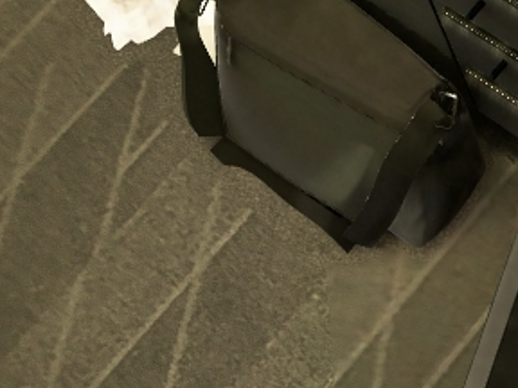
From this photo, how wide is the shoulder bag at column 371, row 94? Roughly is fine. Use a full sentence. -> The shoulder bag at column 371, row 94 is roughly 0.5 m across.
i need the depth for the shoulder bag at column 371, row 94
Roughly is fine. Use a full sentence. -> The shoulder bag at column 371, row 94 has a depth from the camera of 2.0 m.
